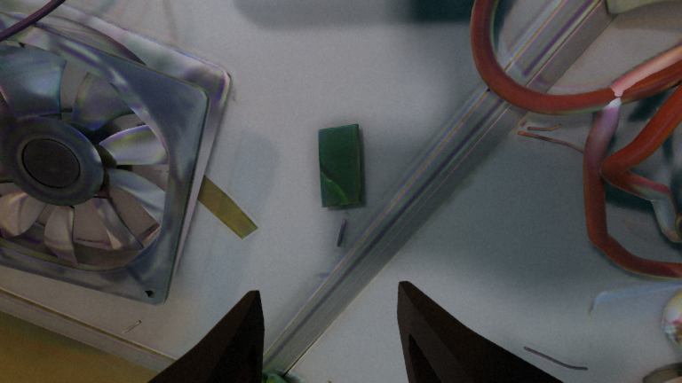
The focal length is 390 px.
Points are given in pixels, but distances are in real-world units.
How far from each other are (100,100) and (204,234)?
8.6cm

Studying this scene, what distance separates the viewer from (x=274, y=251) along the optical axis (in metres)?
0.23

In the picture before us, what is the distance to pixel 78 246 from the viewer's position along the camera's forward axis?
0.713ft

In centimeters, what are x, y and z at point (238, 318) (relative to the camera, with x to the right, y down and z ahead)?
(-2.4, 2.9, 9.1)

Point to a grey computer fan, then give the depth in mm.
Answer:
(53, 170), 178 mm

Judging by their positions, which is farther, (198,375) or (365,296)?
(365,296)

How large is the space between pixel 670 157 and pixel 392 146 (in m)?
0.15

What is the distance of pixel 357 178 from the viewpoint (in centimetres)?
20.9

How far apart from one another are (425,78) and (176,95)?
11.4cm

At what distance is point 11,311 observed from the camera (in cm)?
23.7

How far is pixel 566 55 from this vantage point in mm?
186

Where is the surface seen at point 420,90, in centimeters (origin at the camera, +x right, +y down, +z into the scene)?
(3.9, -5.0, 19.4)

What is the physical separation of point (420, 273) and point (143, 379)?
0.652 ft

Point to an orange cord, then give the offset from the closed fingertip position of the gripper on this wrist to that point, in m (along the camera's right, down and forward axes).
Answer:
(630,90), offset (0.138, -0.080, 0.068)

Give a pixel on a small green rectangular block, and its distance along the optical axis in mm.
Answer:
(341,137), 199 mm

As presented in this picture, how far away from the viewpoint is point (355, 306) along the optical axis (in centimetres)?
25.0

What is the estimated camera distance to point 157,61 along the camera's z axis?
0.18 m

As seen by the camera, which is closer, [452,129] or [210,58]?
[210,58]

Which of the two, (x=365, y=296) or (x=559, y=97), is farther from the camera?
(x=365, y=296)

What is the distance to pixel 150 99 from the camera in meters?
0.16
